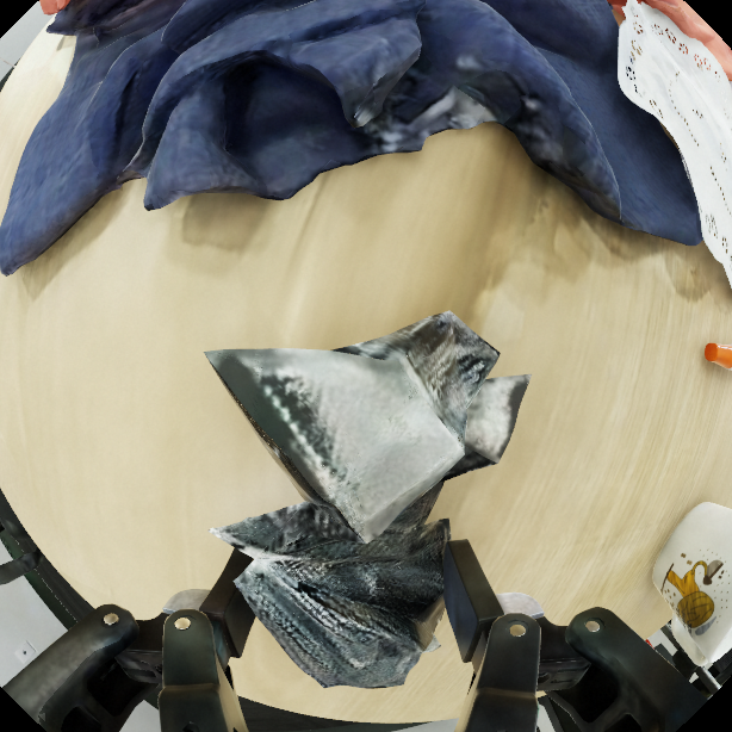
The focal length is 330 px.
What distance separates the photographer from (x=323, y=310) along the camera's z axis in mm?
122

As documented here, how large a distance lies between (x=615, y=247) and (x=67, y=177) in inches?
10.17

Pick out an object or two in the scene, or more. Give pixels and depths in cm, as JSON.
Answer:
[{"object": "white paper doily", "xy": [705, 204], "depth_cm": 10.0}, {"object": "white mug", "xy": [670, 568], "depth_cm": 12.4}]

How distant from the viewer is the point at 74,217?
103 mm

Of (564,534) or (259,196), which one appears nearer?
(259,196)

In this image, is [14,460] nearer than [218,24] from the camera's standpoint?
No

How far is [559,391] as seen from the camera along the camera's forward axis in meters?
0.13

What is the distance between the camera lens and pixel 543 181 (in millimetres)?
116

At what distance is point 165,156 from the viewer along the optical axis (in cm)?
8.5

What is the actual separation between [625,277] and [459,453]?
135 mm

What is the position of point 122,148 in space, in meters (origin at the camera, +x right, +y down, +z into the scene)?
(-0.118, -0.106, 0.107)

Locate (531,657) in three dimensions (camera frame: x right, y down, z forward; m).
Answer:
(0.034, 0.060, 0.044)

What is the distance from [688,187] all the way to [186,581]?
0.34 m

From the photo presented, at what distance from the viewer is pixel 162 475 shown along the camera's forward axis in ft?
0.42

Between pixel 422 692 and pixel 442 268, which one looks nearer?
pixel 442 268

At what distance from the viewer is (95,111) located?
3.28 inches

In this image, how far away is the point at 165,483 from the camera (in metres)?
0.13

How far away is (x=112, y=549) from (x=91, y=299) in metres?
0.14
